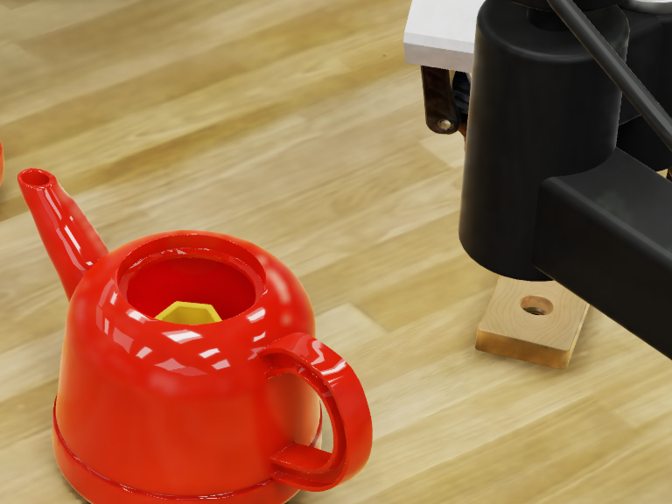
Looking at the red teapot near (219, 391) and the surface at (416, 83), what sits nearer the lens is the red teapot near (219, 391).
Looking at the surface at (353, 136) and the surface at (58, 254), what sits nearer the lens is the surface at (58, 254).
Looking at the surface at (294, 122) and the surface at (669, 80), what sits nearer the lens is the surface at (669, 80).
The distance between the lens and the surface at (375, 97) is one hundred fifty-five centimetres.
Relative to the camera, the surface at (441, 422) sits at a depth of one hundred thirty-six centimetres.
